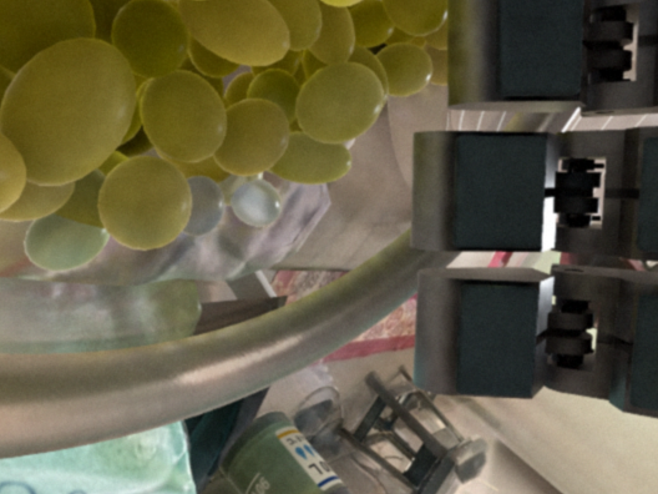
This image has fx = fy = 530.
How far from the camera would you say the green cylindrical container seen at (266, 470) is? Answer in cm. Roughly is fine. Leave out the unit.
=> 180
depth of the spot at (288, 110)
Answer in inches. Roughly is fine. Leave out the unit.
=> 6
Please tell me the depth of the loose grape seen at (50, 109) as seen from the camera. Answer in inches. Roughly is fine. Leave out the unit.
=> 4
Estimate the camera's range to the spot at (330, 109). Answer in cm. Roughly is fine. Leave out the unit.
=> 13
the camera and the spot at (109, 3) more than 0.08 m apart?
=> Yes
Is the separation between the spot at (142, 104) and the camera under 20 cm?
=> Yes
